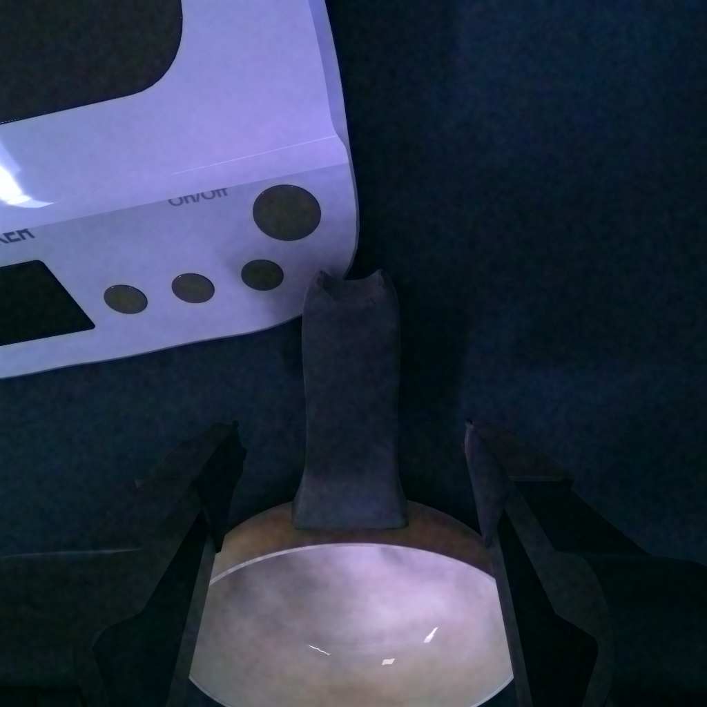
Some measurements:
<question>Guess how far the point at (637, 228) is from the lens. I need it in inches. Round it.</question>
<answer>6 in</answer>
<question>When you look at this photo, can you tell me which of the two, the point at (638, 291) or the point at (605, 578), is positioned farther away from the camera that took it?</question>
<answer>the point at (638, 291)</answer>
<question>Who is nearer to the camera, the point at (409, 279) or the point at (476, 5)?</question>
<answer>the point at (476, 5)</answer>
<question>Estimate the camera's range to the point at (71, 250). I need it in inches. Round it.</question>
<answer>4 in</answer>
